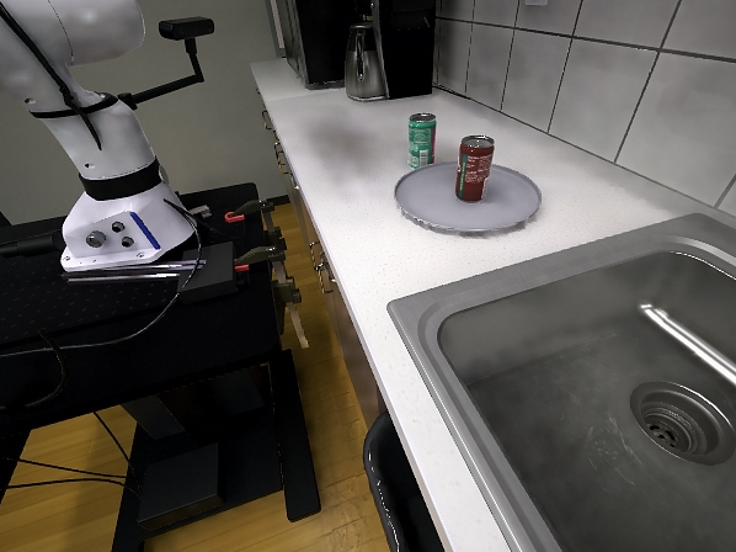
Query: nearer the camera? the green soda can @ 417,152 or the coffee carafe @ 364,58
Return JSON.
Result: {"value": "green soda can"}
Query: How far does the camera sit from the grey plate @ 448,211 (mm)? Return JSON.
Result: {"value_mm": 622}
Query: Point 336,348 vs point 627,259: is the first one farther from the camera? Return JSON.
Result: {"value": true}
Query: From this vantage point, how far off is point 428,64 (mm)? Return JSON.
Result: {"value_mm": 1146}
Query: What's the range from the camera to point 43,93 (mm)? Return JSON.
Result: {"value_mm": 456}
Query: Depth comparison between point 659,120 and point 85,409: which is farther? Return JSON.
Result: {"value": "point 659,120"}
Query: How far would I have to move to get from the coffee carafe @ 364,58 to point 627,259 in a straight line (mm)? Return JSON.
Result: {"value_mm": 998}
